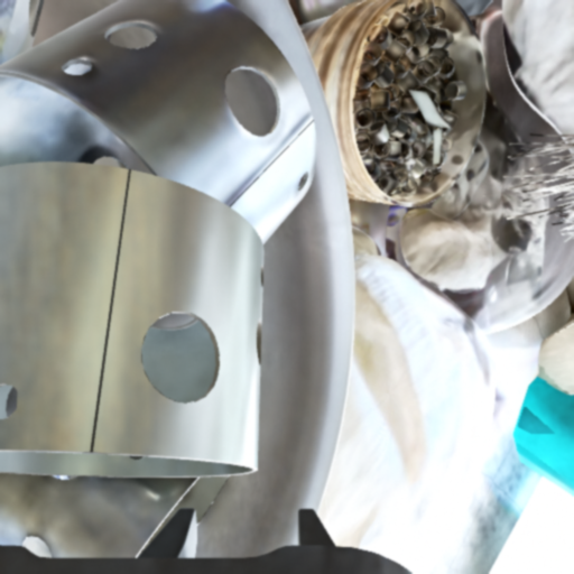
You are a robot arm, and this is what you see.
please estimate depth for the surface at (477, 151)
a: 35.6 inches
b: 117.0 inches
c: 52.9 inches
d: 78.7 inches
a: 35.6 inches
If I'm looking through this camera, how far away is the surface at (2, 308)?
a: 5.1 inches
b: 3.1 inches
a: 5.1 inches
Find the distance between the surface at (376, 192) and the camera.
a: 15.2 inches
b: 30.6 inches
b: 30.6 inches
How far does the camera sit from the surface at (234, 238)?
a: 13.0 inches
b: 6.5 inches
b: 6.5 inches
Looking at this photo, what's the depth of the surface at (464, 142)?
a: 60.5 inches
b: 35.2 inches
b: 35.2 inches
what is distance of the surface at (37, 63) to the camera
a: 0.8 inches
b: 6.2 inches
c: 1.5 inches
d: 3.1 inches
b: 6.2 inches
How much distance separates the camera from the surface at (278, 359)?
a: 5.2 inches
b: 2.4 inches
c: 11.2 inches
c: 11.2 inches
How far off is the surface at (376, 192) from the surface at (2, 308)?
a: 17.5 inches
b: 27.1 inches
b: 27.1 inches
